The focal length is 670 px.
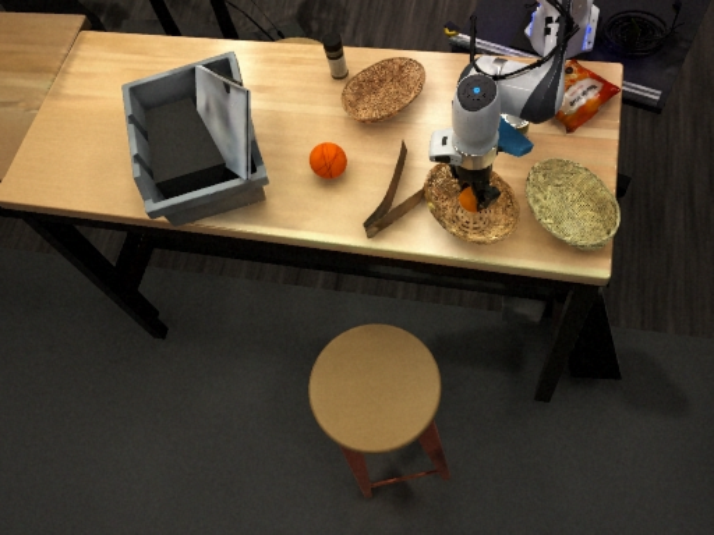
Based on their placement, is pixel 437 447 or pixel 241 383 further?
pixel 241 383

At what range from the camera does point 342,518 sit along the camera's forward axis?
7.241 feet

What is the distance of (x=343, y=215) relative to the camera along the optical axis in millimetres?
1558

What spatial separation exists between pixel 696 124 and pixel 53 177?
2.39 m

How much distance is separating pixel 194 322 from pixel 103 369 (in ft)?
1.26

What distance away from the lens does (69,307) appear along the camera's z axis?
8.963 ft

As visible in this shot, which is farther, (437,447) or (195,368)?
(195,368)

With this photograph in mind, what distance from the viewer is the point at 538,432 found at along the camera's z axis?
7.364 ft

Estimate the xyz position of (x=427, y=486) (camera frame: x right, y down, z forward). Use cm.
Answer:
(23.2, 72.4, 221.5)

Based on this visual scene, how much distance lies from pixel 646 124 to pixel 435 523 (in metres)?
1.78

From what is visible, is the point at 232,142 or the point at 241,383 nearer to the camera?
the point at 232,142

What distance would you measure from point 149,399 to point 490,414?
1242mm

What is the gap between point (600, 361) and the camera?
2189 mm

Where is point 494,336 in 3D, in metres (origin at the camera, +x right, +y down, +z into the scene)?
(0.495, 0.249, 2.420)

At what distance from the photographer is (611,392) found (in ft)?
7.45

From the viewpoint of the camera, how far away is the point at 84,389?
8.379ft

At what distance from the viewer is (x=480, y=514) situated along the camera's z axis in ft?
7.07
